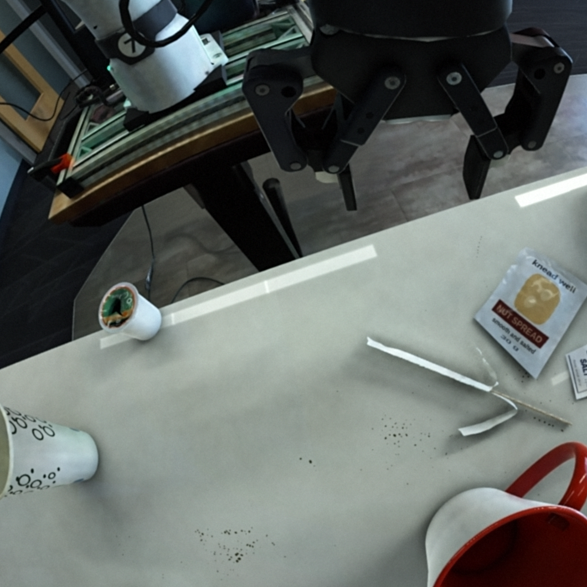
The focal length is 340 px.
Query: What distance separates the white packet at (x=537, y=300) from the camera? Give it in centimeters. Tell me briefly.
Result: 22.4 centimeters.
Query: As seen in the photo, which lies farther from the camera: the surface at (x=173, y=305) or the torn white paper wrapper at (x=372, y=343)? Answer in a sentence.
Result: It's the surface at (x=173, y=305).
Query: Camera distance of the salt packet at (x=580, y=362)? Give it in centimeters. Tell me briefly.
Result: Looks like 20.2 centimeters.
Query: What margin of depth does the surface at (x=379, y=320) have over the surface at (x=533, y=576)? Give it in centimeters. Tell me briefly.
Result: Around 14.4 centimeters deeper.
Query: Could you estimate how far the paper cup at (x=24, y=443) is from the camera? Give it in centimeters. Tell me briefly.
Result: About 19.7 centimeters from the camera.
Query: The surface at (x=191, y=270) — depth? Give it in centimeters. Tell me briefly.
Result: 142.5 centimeters.
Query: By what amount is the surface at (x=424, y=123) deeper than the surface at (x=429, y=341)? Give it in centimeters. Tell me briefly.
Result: 115.3 centimeters behind.
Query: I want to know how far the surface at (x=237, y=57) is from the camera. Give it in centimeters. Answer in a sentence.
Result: It's about 45.2 centimeters away.
